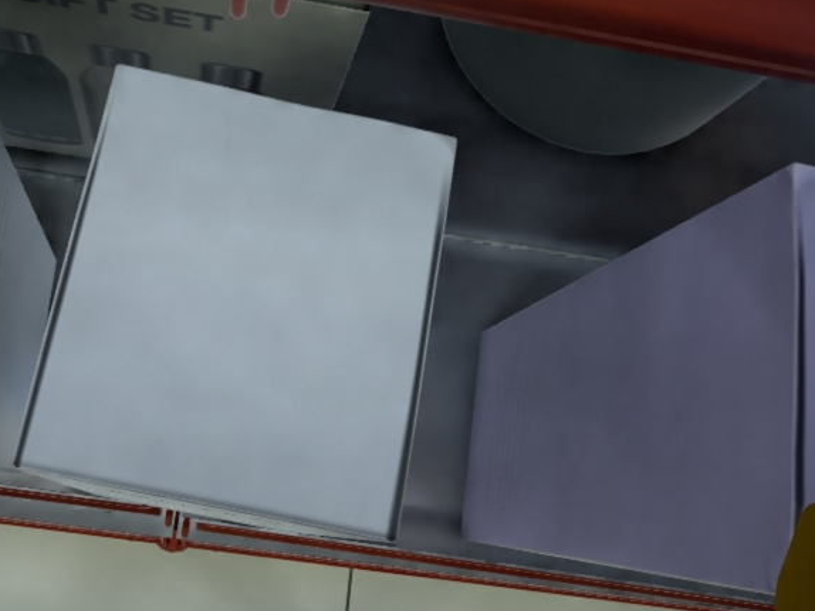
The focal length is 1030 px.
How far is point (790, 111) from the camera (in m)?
0.563
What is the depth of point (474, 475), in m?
0.470
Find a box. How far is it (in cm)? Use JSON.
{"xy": [318, 235], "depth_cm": 24.7}
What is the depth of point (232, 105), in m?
0.255
